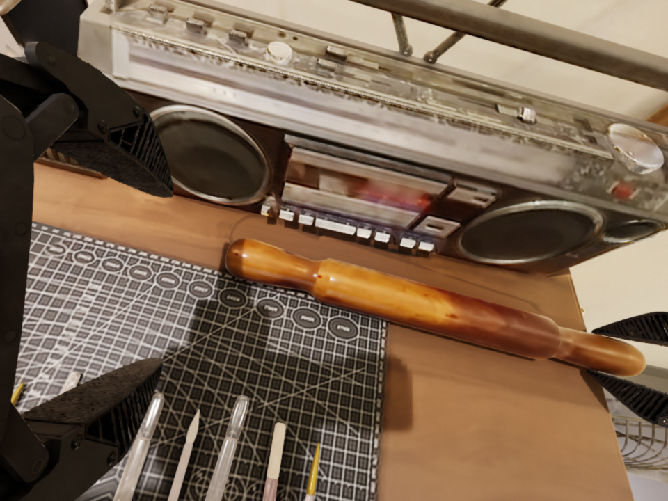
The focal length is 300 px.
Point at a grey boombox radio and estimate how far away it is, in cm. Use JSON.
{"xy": [330, 165], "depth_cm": 23.7}
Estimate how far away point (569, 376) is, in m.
0.302
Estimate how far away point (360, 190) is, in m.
0.258
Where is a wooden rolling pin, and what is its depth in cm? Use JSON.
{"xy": [275, 264], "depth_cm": 26.2}
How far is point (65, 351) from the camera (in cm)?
23.8
